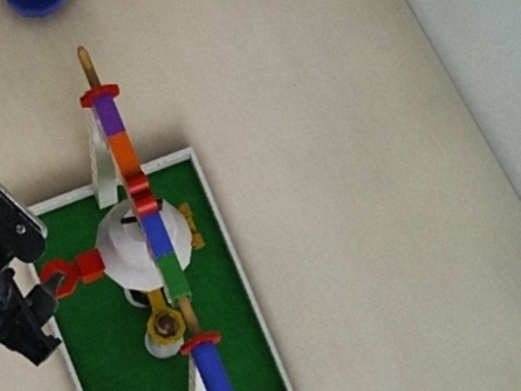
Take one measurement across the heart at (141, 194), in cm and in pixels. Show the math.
True size ≈ 3.4 cm
Endpoints: (141, 171), (141, 216)
Size in pixels = 216 - 171 = 45 px
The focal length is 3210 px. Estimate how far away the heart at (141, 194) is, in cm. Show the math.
Distance = focal length × true size / size in pixels = 3210 × 3.4 / 45 = 242.5 cm
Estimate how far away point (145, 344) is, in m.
2.616
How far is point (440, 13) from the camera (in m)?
2.615
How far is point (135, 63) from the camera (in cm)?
269.5
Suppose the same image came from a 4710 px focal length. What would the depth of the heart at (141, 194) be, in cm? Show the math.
Distance = focal length × true size / size in pixels = 4710 × 3.4 / 45 = 355.9 cm
